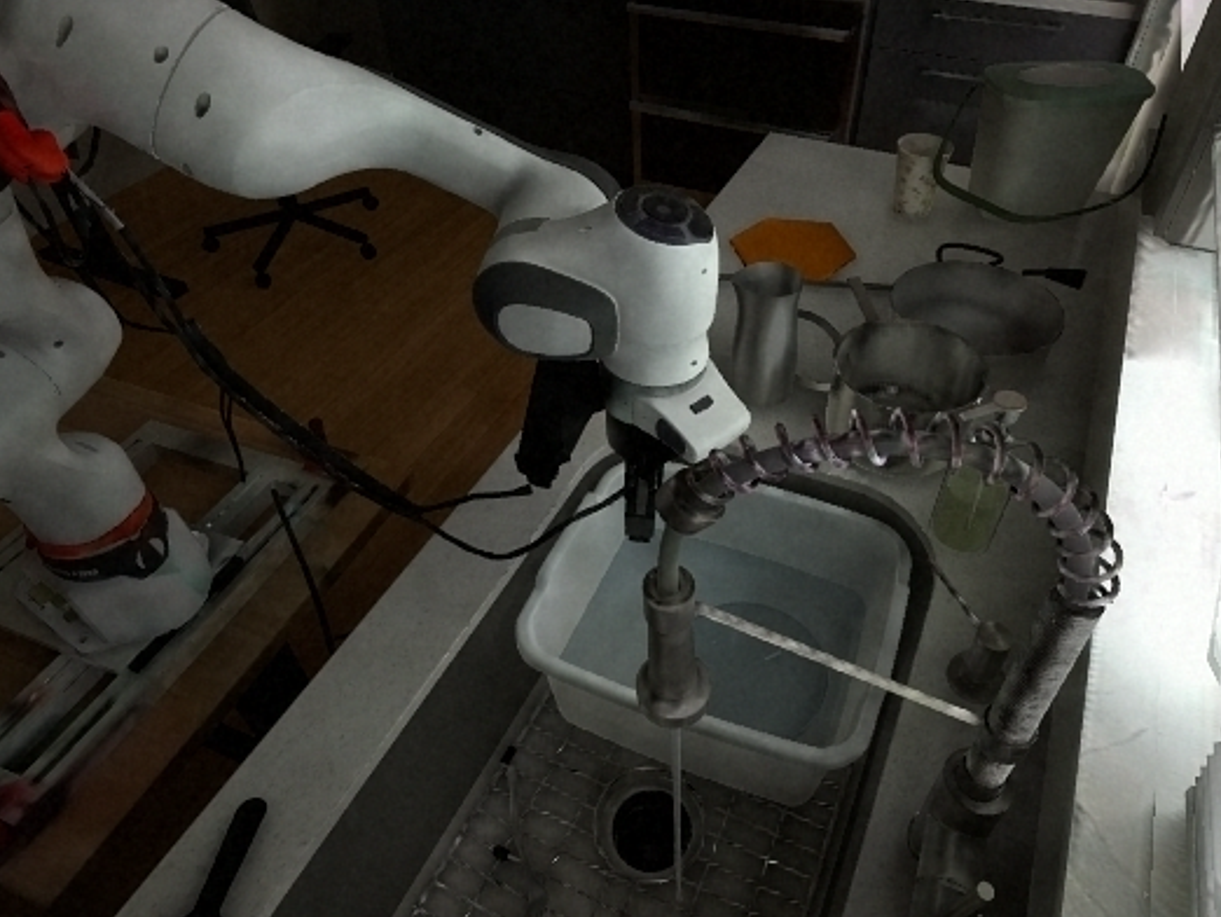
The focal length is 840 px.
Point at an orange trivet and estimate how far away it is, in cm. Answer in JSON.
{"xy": [791, 244], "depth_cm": 131.5}
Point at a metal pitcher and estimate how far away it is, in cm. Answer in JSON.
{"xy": [770, 349], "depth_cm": 98.6}
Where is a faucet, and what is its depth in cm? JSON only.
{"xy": [948, 812], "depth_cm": 59.2}
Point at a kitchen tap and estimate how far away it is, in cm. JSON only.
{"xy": [1016, 702], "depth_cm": 49.6}
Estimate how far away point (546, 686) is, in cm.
101.9
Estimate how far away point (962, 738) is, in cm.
73.2
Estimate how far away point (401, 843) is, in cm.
81.7
